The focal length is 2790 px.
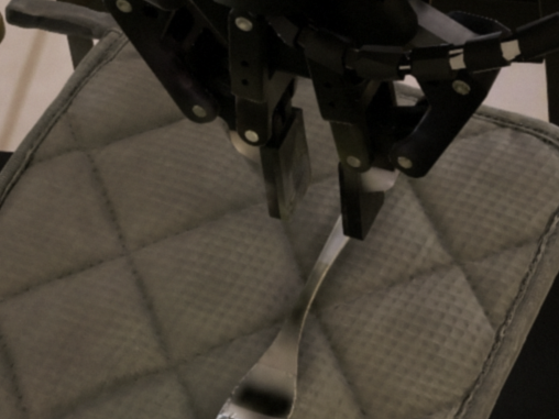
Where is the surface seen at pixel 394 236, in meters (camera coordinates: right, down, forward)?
(0.041, 0.010, 0.990)

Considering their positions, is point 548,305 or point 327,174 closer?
point 327,174

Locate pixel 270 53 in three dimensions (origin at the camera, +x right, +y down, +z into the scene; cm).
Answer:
(-0.3, -5.0, 89.7)

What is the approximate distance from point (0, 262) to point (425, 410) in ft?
0.551

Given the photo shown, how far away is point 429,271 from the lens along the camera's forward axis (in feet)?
3.219

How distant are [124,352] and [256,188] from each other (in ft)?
0.275

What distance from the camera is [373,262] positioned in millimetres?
984

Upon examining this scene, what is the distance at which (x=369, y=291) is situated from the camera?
3.209 ft

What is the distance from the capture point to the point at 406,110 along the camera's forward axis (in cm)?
91.5

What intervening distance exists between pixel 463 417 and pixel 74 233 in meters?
0.163

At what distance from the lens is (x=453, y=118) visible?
87.9cm

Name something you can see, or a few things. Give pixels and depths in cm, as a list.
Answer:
- silver fork (254, 401): 95.1 cm

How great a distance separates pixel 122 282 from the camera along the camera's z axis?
3.250 ft

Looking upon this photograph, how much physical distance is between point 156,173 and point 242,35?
14.4cm

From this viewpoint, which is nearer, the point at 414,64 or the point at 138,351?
the point at 414,64

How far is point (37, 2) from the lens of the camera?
1.088 metres

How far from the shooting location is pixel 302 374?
95.6 centimetres

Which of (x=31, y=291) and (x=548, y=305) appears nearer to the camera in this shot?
(x=31, y=291)
